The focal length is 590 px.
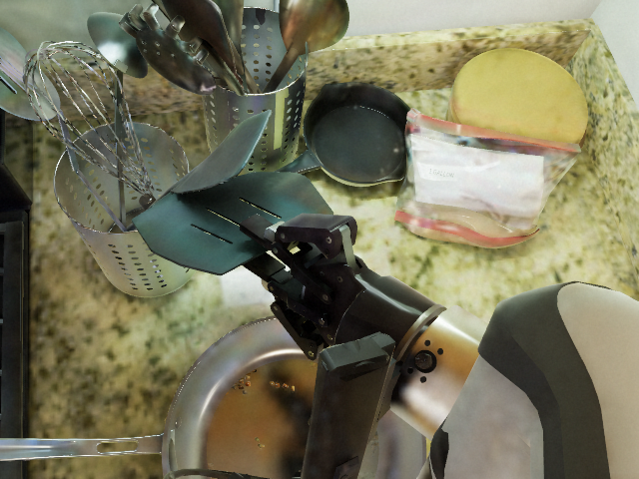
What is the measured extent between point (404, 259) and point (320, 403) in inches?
16.75

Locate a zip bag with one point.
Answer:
(458, 206)

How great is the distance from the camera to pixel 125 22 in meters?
0.530

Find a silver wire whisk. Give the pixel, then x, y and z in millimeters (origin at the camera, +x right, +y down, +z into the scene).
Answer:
(147, 198), at (-181, -43, 621)

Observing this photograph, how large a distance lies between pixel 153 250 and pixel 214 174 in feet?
0.281

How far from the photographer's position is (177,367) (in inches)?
26.19

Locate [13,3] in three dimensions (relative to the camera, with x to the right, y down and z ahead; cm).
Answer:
(-32.3, -24.9, 62.4)

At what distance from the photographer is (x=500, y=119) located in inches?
29.74

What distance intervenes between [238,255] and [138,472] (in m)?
0.293

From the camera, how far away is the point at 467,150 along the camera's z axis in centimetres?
72.8

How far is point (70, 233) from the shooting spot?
71.6cm

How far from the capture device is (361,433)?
0.377m

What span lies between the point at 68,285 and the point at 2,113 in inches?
8.18

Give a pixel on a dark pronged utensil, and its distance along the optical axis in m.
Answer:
(161,42), 0.531 m

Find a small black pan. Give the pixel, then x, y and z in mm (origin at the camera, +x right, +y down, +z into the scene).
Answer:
[366, 131], at (66, -150, 818)

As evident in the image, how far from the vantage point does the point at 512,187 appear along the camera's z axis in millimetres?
709

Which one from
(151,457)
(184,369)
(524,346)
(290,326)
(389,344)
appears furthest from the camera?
(184,369)

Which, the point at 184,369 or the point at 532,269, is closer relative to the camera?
the point at 184,369

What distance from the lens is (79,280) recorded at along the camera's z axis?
2.274ft

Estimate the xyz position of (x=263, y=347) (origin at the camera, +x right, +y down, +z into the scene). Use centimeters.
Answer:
(-6.4, 12.3, 67.3)

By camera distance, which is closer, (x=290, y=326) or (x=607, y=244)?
(x=290, y=326)
